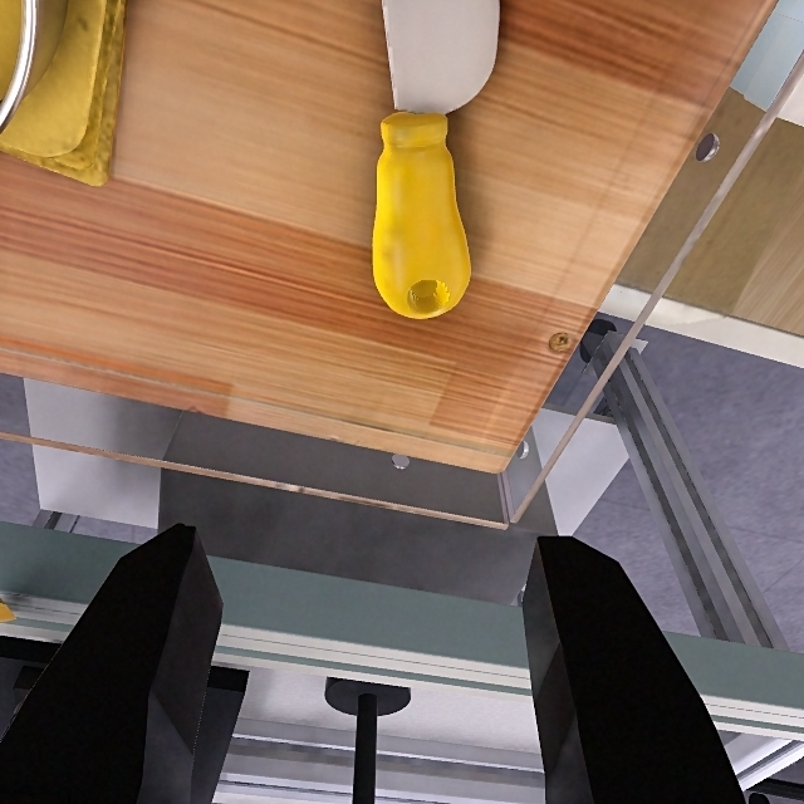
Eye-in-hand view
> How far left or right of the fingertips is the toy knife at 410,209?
0.7 centimeters to the right
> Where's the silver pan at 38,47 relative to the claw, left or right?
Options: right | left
left
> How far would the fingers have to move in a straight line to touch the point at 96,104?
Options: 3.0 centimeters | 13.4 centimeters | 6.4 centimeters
13.4 centimeters
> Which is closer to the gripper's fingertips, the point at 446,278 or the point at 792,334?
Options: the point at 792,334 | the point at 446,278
the point at 446,278
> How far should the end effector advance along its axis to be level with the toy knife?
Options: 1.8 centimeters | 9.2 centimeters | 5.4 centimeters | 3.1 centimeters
9.2 centimeters
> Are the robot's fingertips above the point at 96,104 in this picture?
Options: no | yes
no
